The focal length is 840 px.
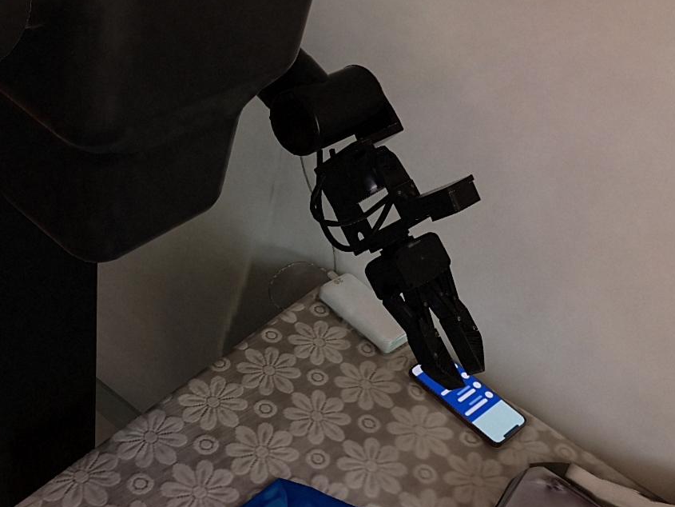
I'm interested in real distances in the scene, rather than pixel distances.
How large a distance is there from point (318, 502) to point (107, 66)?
0.636 metres

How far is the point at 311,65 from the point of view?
942mm

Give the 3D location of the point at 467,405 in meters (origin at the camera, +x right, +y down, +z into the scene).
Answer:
(0.182, 0.211, 1.166)

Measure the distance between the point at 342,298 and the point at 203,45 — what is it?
27.80 inches

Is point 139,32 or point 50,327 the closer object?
point 139,32

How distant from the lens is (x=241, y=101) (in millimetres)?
708

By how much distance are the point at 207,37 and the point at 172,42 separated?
0.036 metres

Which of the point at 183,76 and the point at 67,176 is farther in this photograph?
the point at 67,176

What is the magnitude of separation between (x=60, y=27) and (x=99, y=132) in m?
0.080

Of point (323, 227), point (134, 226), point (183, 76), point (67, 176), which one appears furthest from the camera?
point (323, 227)

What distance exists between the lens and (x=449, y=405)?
115.9 cm

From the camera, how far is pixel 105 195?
665 mm

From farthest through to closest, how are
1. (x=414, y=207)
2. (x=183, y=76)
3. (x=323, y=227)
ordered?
(x=323, y=227), (x=414, y=207), (x=183, y=76)

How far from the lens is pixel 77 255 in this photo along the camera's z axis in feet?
2.338

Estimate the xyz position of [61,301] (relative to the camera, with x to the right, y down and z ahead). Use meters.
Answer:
(-0.321, 0.056, 0.968)

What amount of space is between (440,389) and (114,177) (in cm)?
66.5

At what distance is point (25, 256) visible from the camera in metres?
0.879

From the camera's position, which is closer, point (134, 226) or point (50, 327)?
point (134, 226)

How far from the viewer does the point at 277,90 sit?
3.066 ft

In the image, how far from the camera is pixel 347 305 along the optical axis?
1254 millimetres

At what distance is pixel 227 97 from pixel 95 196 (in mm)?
131

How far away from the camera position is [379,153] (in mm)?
913

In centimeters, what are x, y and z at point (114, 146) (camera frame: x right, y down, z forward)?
(-16.2, -7.8, 60.9)
